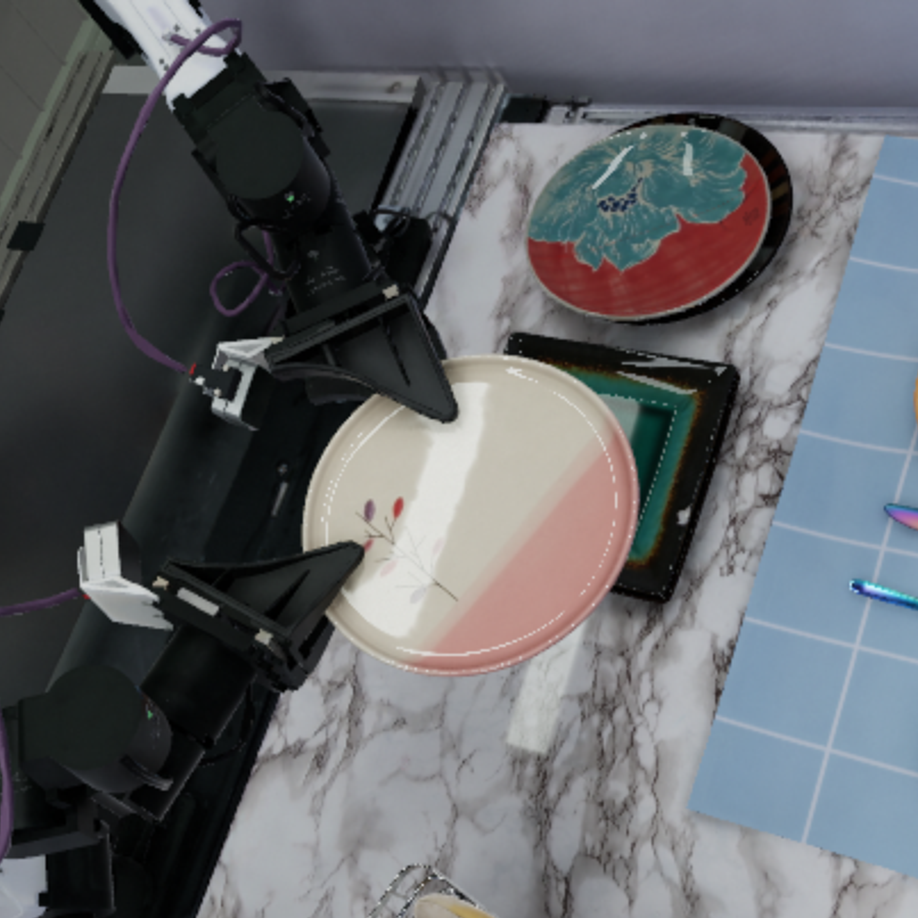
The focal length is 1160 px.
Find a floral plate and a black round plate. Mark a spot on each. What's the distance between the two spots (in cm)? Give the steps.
Floral plate: pixel (686, 240), depth ≈ 104.4 cm
Black round plate: pixel (771, 153), depth ≈ 103.4 cm
Offset in the image plane ≈ 10.4 cm
Depth offset = 104.4 - 103.4 = 1.0 cm
Total distance = √(offset in the image plane² + depth offset²) = √(10.4² + 1.0²) = 10.4 cm
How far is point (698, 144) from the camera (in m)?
1.070
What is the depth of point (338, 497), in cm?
75.1
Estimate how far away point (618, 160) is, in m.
1.097
